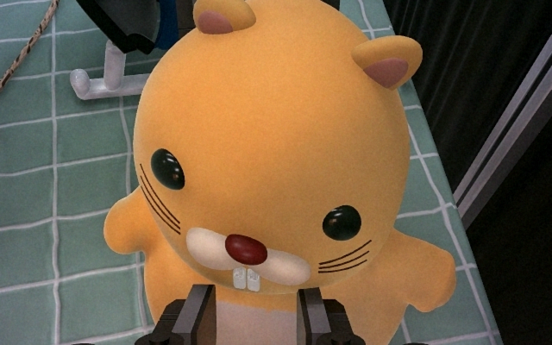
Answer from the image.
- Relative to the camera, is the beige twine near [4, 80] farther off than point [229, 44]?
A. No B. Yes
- B. Yes
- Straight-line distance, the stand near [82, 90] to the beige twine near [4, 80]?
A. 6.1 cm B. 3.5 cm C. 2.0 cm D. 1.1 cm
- A. 6.1 cm
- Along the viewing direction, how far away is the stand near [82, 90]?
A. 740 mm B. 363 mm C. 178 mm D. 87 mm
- B. 363 mm
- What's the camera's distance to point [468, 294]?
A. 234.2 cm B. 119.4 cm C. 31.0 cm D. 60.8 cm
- C. 31.0 cm
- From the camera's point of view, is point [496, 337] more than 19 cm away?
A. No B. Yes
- B. Yes
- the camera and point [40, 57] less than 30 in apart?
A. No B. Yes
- B. Yes
